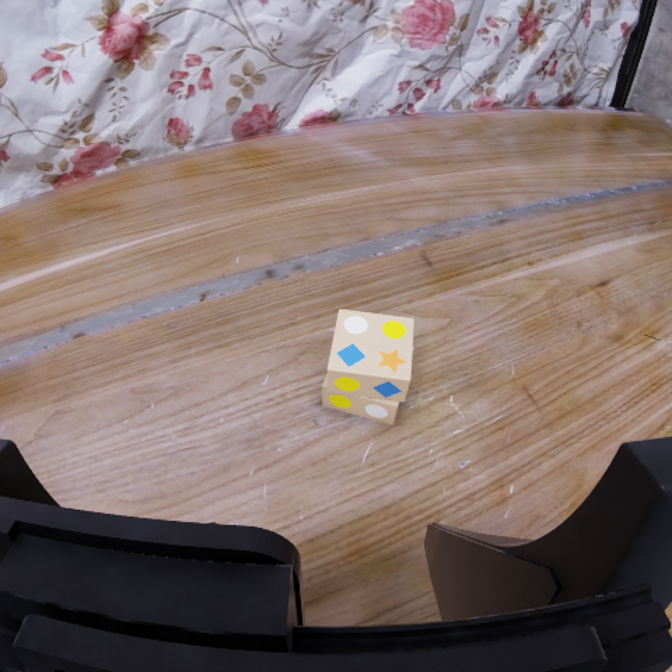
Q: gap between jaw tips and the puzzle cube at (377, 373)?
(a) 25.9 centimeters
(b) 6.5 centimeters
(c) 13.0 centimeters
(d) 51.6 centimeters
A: c
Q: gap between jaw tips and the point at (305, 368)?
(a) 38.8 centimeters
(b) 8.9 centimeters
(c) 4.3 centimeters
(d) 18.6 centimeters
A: d
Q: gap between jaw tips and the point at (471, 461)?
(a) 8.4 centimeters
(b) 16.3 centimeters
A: b
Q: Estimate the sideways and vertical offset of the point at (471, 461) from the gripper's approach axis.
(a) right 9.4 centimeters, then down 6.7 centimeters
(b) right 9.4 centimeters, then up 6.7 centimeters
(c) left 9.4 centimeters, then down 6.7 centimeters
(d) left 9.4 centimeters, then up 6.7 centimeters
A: a
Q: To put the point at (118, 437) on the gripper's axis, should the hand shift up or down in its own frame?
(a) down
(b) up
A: a
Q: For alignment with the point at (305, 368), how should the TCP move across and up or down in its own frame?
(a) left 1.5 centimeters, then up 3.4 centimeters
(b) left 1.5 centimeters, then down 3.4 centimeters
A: b
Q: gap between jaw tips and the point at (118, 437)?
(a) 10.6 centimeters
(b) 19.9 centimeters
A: b
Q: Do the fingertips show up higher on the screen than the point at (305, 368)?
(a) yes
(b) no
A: b
